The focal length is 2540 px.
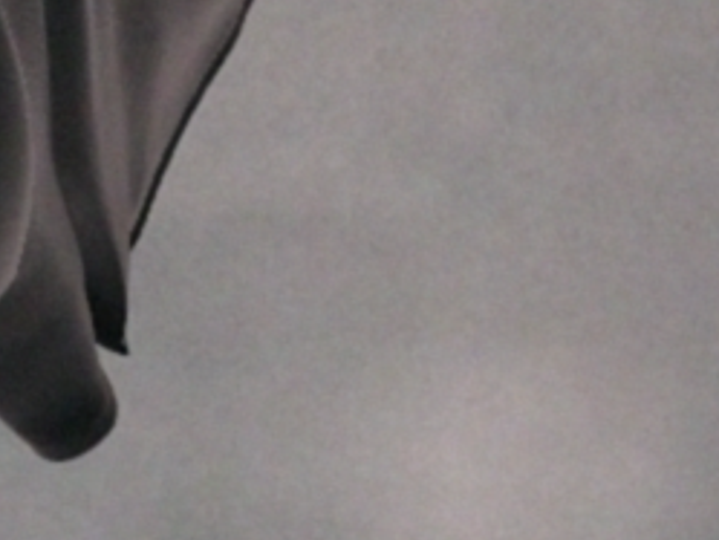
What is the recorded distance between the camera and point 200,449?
1.904m

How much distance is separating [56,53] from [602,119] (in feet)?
3.582

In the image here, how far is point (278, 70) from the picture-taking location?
197.3 centimetres

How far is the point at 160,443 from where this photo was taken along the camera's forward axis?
190.2 cm

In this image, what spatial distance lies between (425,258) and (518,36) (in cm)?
19.6

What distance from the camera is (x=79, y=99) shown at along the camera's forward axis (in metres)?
1.012

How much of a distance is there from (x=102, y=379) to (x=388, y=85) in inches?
23.77

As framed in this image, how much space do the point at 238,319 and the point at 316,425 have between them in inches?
3.96

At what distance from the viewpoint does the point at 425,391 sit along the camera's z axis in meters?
1.932

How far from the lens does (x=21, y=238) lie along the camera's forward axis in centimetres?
101.6

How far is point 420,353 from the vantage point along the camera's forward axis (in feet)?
6.357

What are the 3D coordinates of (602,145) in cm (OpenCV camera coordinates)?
(19.0, -9.7, 198.8)

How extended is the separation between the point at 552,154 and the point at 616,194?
5.9 centimetres

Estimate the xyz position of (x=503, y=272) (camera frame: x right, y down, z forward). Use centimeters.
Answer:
(11.1, 0.2, 195.8)

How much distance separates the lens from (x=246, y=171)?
6.408 ft

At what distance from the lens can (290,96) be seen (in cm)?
196.9

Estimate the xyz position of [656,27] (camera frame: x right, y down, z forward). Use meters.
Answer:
(0.237, -0.193, 2.014)
